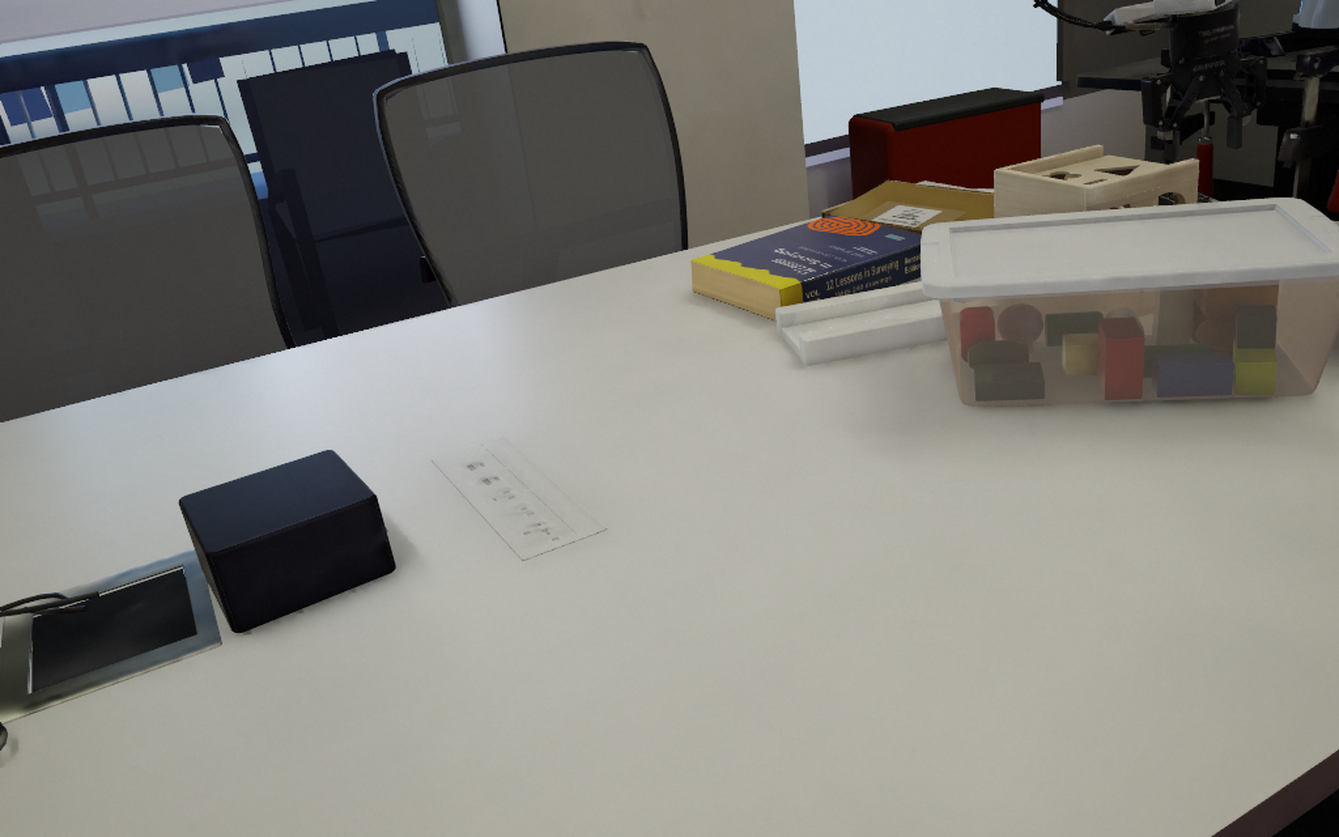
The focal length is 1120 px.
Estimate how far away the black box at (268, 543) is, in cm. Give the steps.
Actual size: about 12.9 cm
Edges: (201, 568), (379, 505)
Size in pixels = sqrt((379 - 201)^2 + (568 - 505)^2) = 189 px
Distance from the camera = focal length * actual size / size in pixels = 1120 * 12.9 / 189 = 76.4 cm
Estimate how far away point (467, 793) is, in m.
0.613
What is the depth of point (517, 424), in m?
1.079
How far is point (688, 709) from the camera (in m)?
0.654
